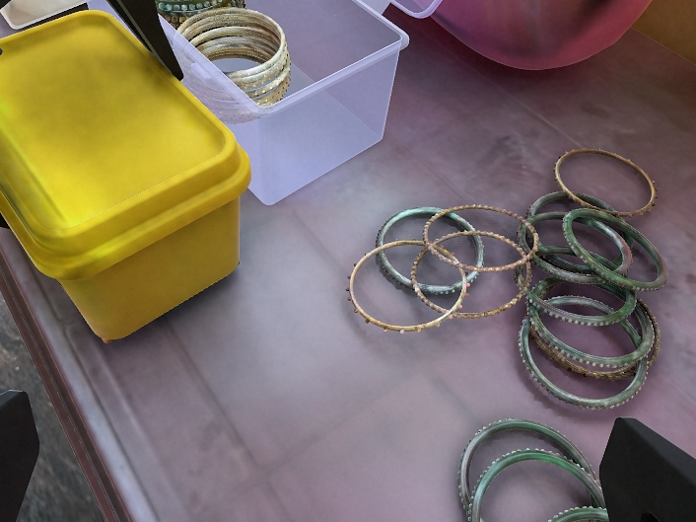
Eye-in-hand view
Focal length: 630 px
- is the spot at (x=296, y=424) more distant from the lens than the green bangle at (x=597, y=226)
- Nope
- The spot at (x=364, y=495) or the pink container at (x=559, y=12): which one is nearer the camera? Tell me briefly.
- I'd say the spot at (x=364, y=495).
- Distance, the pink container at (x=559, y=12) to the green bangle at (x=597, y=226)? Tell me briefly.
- Just about 12.5 cm.
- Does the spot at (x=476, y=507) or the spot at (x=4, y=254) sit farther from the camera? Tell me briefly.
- I'd go with the spot at (x=4, y=254).
